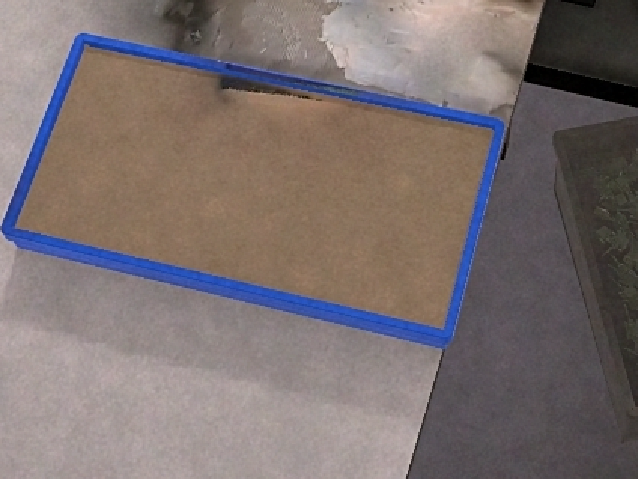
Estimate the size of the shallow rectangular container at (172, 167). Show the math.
Actual size ≈ 77.8 cm
Edge pixels: (39, 130), (478, 235)
Size in pixels = √((478 − 39)² + (235 − 130)²) = 451 px
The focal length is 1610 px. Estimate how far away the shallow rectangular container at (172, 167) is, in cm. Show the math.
Distance = focal length × actual size ÷ size in pixels = 1610 × 77.8 ÷ 451 = 277.7 cm
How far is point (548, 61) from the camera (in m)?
3.523
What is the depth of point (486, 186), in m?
2.675
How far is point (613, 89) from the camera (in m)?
3.543
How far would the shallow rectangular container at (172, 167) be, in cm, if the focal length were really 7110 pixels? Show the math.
Distance = focal length × actual size ÷ size in pixels = 7110 × 77.8 ÷ 451 = 1226.5 cm
